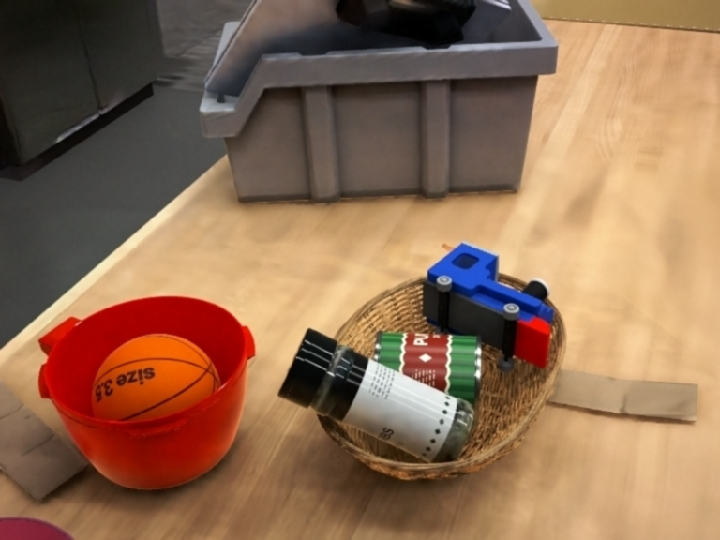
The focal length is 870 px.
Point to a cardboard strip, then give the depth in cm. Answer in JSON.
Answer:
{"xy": [28, 462], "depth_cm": 62.2}

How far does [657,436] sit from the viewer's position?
2.057 feet

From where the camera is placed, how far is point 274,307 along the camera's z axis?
2.545 feet

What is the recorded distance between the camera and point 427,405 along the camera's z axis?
1.815 feet

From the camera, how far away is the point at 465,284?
2.068ft

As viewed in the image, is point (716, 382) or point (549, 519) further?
point (716, 382)

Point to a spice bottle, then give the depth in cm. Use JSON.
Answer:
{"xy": [408, 425], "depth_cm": 55.0}

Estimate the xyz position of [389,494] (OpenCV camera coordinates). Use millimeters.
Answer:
(20, 153, 590)

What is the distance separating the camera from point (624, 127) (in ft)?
3.50

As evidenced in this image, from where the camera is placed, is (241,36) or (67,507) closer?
(67,507)

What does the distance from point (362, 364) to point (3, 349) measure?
0.36m

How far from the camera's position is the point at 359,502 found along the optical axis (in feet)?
1.92

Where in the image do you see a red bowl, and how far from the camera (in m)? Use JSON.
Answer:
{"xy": [178, 437], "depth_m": 0.559}

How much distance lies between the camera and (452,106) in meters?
0.87

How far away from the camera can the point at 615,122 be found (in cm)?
108.0

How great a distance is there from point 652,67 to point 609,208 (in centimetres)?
42.4

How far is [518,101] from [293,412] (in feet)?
1.33

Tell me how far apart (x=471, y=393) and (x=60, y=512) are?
290mm

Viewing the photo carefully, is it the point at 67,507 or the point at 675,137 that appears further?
the point at 675,137

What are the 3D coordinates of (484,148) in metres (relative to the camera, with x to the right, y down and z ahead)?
(0.129, -0.126, 0.902)

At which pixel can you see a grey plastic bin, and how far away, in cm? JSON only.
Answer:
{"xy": [376, 130], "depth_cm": 88.6}
